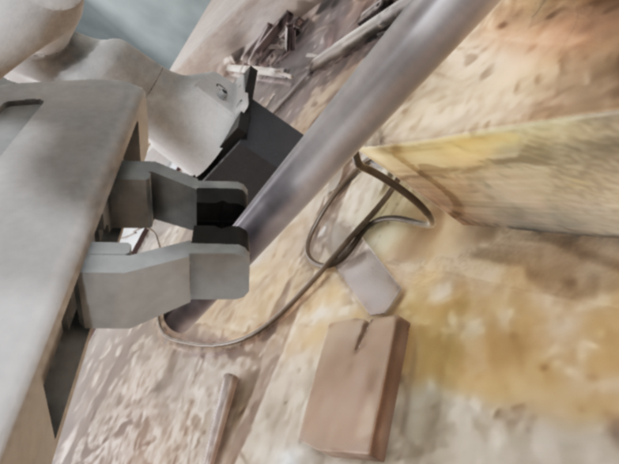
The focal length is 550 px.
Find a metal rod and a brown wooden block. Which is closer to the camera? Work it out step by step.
Metal rod: at (224, 396), depth ~ 68.8 cm
Brown wooden block: at (349, 407), depth ~ 48.0 cm
Depths: 48.0 < 68.8
Closer to the camera: brown wooden block
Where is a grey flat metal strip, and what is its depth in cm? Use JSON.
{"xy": [378, 294], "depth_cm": 55.6}
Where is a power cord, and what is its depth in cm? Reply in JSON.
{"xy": [391, 182], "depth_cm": 45.5}
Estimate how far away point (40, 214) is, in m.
0.16
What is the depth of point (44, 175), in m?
0.18
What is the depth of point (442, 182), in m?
0.45
